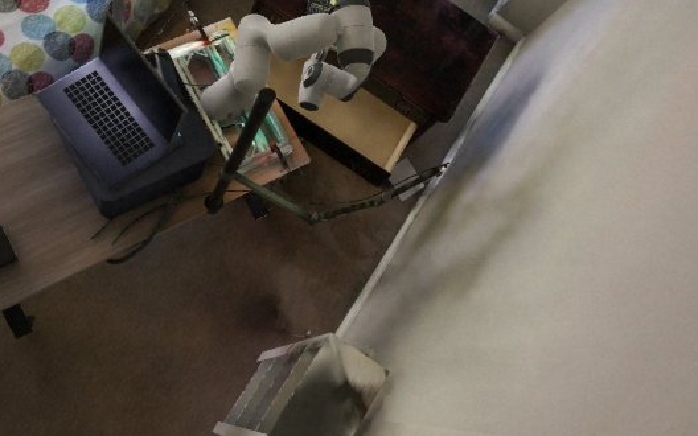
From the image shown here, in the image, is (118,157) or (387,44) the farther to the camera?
(387,44)

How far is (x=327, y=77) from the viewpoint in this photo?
7.567 ft

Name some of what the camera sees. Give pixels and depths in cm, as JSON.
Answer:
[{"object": "open laptop computer", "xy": [127, 122], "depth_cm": 201.0}, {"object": "dresser drawer", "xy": [385, 95], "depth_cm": 272.3}]

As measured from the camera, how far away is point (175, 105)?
184.9 cm

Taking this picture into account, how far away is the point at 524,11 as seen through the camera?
3.650 meters

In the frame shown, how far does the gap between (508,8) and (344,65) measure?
2.048 meters

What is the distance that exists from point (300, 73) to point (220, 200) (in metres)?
0.872

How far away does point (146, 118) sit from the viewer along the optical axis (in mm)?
2032

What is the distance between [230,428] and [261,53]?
1.381 meters

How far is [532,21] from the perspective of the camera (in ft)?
12.094

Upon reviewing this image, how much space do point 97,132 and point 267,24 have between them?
23.64 inches

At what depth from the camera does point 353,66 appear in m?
1.943

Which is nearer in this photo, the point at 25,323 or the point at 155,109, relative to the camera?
the point at 155,109

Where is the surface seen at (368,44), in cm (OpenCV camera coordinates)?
(5.3, -48.8, 193.3)

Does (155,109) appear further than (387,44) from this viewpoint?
No

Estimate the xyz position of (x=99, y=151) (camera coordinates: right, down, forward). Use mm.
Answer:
(-733, -197, 1964)

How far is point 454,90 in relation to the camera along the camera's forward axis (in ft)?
8.869

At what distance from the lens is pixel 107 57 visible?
198.0 centimetres
